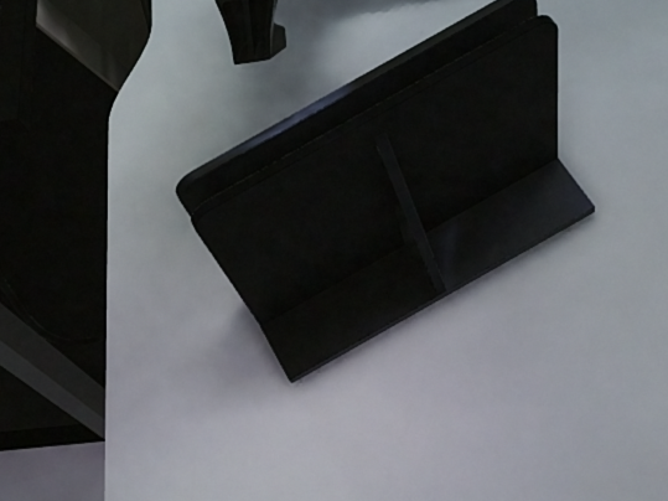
I need the width of the black knife stand.
[A] 15.8 cm [B] 1.7 cm [C] 7.4 cm [D] 3.5 cm

[A]

Say the depth of the black knife stand.
[A] 163.8 cm [B] 51.3 cm [C] 91.7 cm [D] 28.7 cm

[B]

